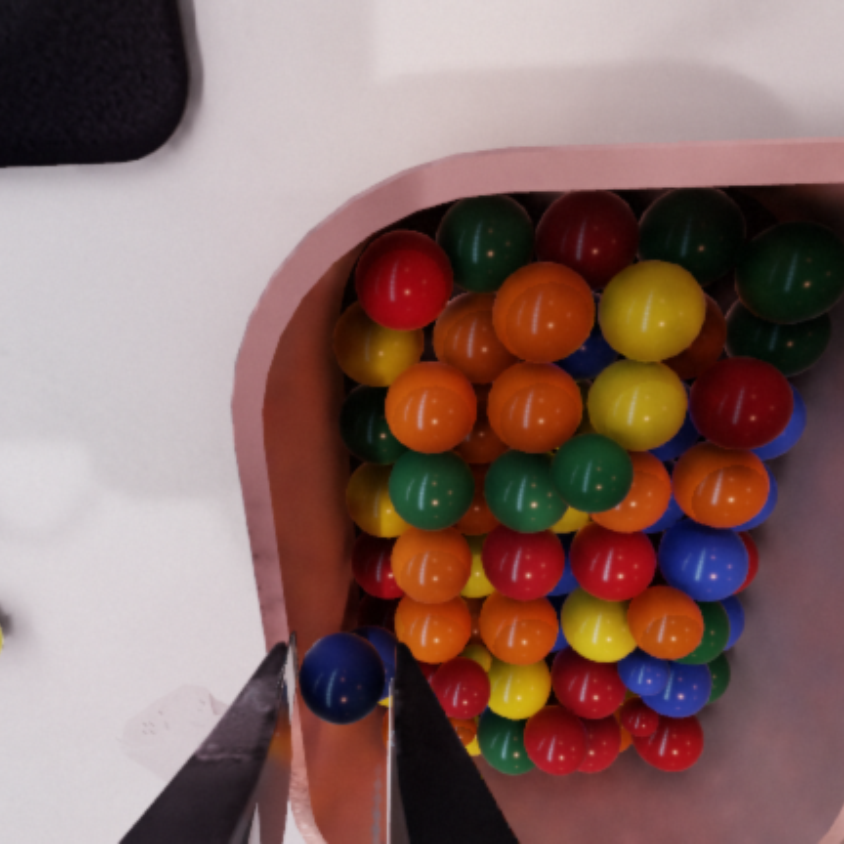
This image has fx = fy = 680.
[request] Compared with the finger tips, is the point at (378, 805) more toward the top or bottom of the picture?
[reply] Bottom
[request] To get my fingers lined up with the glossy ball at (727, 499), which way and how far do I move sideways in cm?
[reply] Right: 7.0 cm
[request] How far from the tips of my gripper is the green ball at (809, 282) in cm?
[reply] 9.6 cm
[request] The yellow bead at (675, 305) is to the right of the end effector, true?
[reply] Yes
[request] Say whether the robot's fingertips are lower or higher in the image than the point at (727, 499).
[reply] Lower
